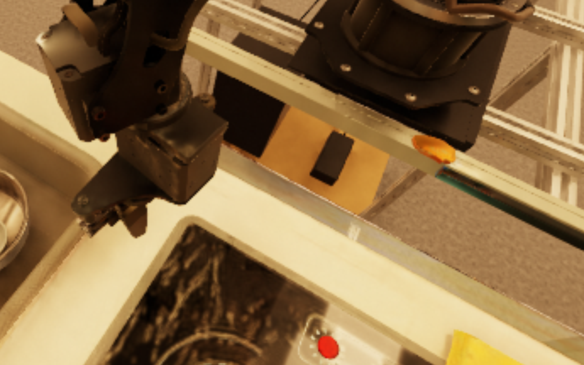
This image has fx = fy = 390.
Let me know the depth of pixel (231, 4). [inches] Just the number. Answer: 16.1
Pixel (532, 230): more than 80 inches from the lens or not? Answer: no
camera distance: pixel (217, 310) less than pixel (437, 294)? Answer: yes
